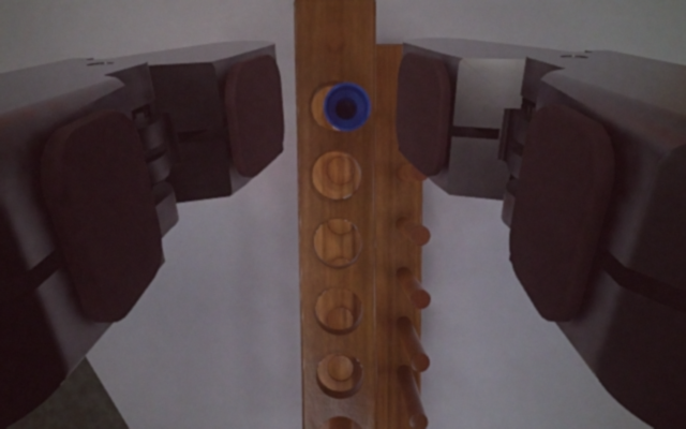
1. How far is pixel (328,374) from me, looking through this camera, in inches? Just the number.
10.7
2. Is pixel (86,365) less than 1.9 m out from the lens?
Yes
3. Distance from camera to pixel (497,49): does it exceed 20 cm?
No
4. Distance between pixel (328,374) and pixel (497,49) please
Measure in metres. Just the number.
0.218
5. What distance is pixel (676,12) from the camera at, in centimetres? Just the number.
26.4
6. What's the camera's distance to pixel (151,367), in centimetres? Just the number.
28.8
